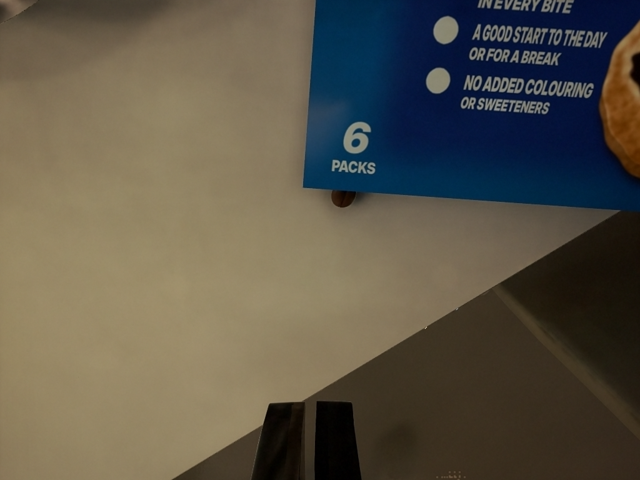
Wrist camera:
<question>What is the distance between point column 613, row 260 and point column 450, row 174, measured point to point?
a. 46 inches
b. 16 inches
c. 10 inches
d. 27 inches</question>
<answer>b</answer>
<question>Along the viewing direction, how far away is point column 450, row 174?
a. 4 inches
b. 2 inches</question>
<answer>a</answer>
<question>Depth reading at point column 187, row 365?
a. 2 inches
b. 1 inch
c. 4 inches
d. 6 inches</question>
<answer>d</answer>
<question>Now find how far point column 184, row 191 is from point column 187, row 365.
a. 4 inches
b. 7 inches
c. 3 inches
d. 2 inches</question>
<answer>c</answer>
